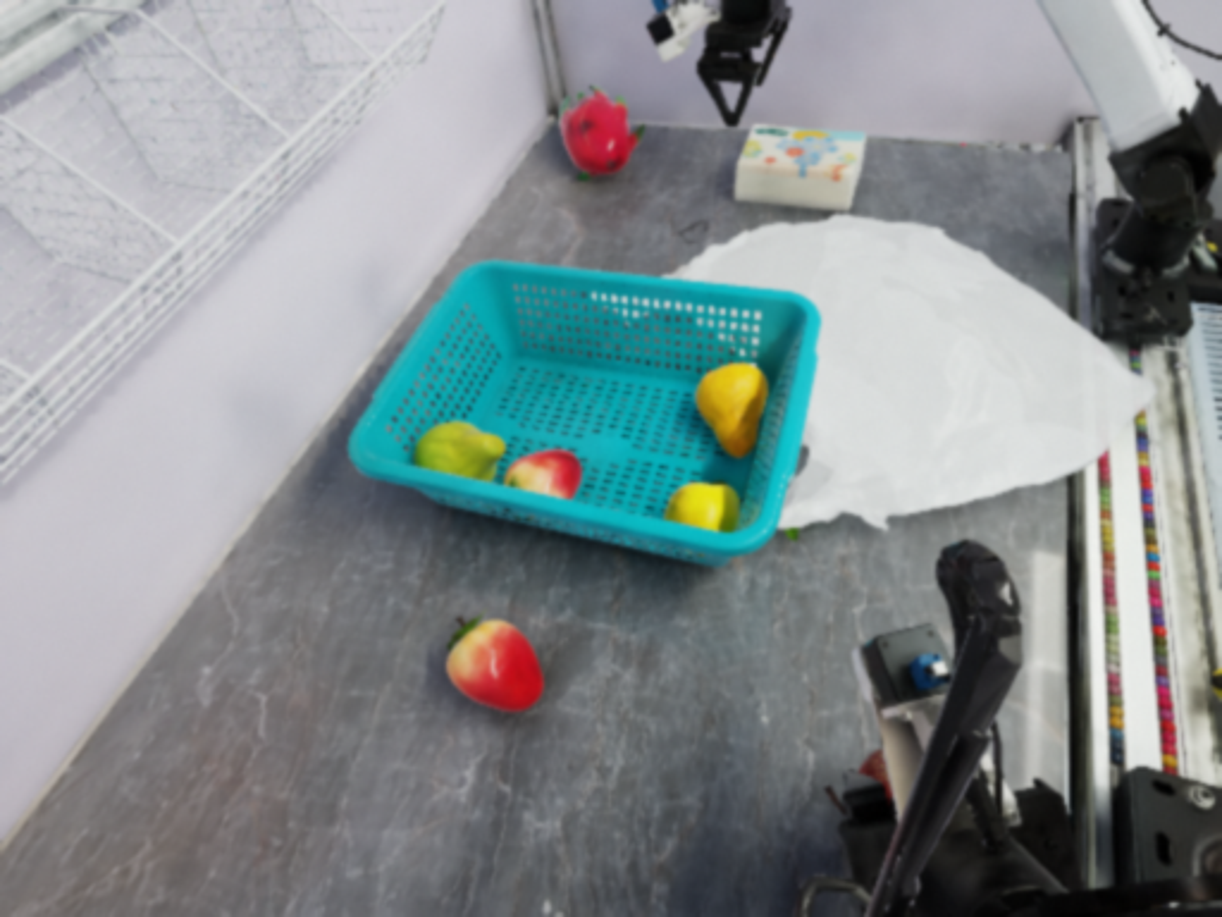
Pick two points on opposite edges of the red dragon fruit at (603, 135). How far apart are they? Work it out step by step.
Physical span ≈ 10.0 cm
Edges: (588, 98), (618, 169)
Apparent span = sqrt((618 - 588)^2 + (169 - 98)^2) = 77 px
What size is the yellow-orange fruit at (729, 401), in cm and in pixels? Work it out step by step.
Physical span ≈ 7.4 cm
Edges: (719, 443), (739, 363)
Apparent span = sqrt((739 - 719)^2 + (443 - 363)^2) = 82 px
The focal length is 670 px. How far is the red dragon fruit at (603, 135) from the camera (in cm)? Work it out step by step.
Depth = focal length * physical span / apparent span = 670 * 10.0 / 77 = 87.0 cm
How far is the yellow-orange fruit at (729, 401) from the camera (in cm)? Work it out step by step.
Depth = focal length * physical span / apparent span = 670 * 7.4 / 82 = 60.5 cm
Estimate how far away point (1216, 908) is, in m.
0.160
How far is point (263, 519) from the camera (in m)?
0.655
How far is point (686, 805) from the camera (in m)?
0.459
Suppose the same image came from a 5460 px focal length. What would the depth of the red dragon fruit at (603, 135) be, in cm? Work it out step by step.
Depth = focal length * physical span / apparent span = 5460 * 10.0 / 77 = 709.1 cm
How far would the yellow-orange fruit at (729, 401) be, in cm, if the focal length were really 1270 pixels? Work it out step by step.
Depth = focal length * physical span / apparent span = 1270 * 7.4 / 82 = 114.6 cm
